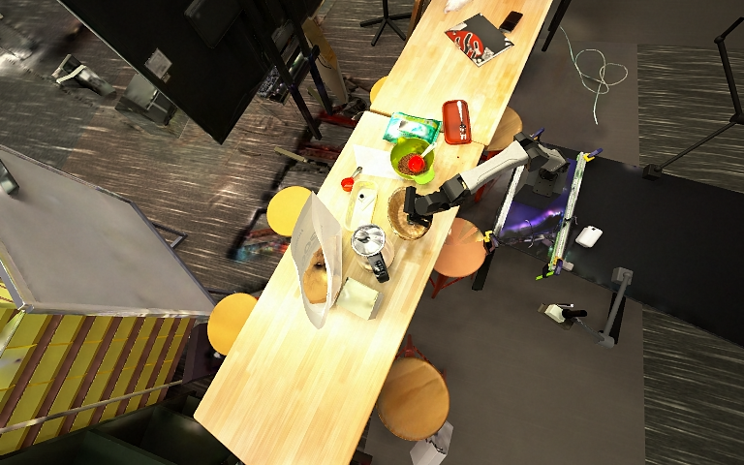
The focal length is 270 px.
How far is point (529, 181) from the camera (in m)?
1.12
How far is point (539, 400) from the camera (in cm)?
168.6
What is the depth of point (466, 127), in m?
1.24
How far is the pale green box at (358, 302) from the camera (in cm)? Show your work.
True size ~ 10.1 cm
Endpoints: (353, 313), (367, 286)
Size in the image = sqrt((367 - 353)**2 + (313 - 286)**2) = 30 px
Depth = focal length * true size / size in the image = 270 * 10.1 / 30 = 90.9 cm
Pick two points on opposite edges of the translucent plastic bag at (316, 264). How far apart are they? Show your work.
True size ~ 38.6 cm
Endpoints: (316, 195), (316, 328)
Size in the image = 328 - 195 = 133 px
